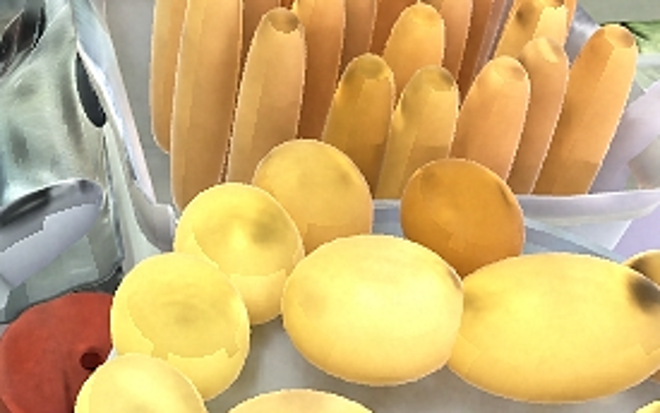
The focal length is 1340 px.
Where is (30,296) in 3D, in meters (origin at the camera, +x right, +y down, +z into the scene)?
(-0.235, 0.071, 1.033)

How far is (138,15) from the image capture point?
44.47 inches

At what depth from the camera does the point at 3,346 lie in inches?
63.83

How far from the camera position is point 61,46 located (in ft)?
4.059

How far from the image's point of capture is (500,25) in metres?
1.164

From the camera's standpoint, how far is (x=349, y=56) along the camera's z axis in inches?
39.76

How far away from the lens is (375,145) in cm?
92.1

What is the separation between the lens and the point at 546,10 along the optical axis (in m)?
0.987

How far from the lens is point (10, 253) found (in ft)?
3.378

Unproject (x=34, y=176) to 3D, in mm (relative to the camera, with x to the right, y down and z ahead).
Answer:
(-250, -26, 1120)
